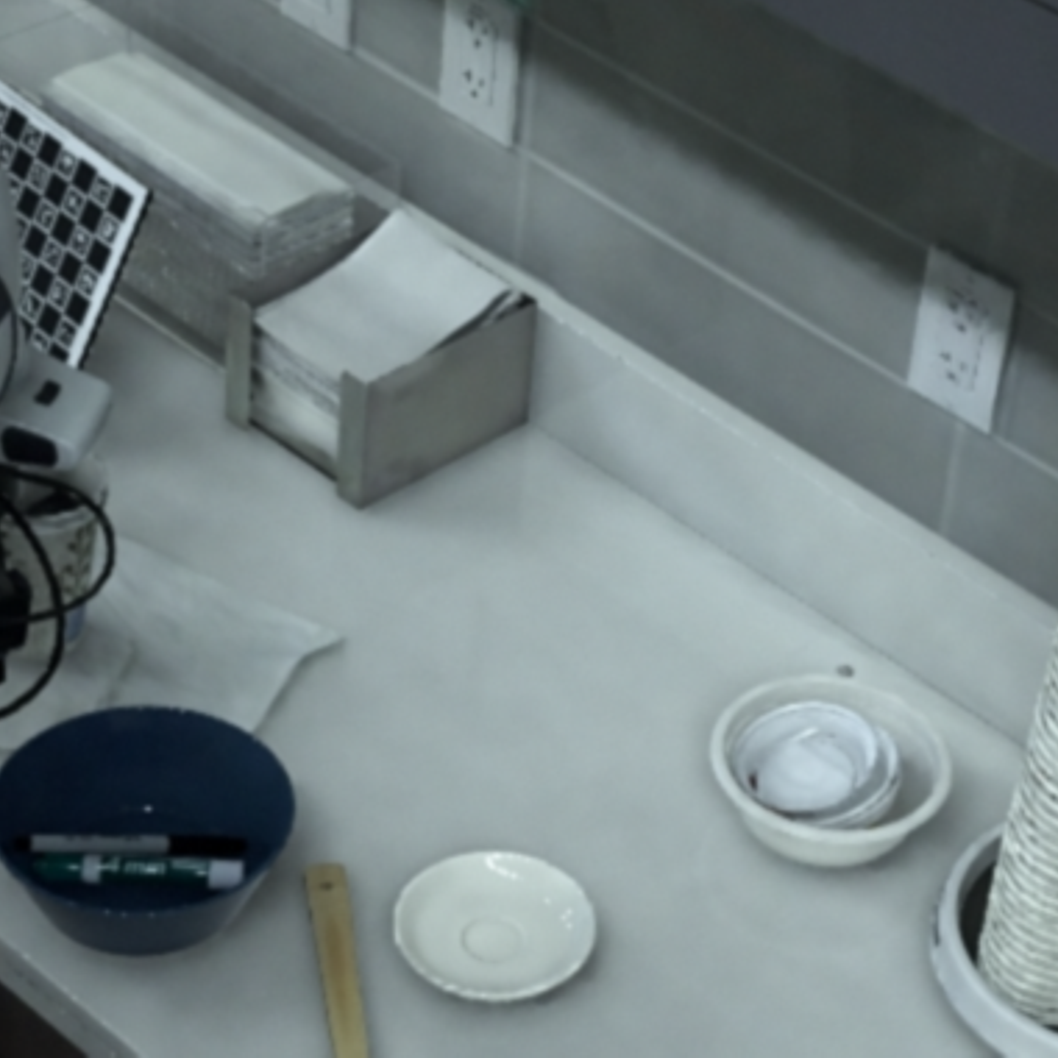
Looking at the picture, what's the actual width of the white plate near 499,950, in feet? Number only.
0.4

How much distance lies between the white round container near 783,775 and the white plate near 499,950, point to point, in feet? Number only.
0.7

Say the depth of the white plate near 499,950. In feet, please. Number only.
6.3

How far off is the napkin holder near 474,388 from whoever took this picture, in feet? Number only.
7.5

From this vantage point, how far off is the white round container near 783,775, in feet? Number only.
6.7

